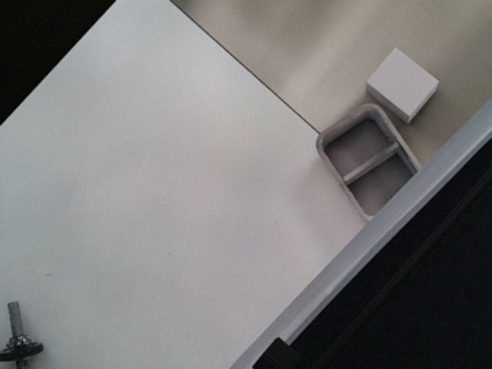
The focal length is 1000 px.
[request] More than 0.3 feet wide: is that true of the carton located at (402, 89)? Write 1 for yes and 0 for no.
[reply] 1
